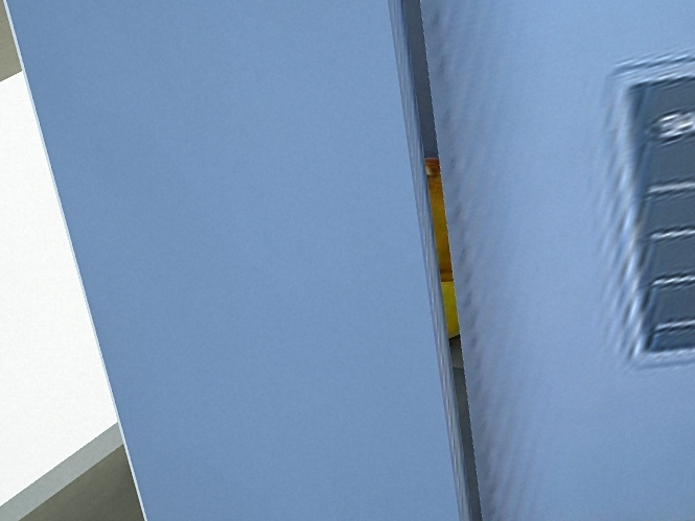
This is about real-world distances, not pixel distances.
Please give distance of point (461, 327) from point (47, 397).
About 33.9 inches

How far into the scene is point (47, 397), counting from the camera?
About 55.2 inches

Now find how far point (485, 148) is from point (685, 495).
About 7.7 inches

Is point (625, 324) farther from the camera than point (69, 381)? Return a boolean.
False

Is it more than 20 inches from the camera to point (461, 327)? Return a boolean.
True

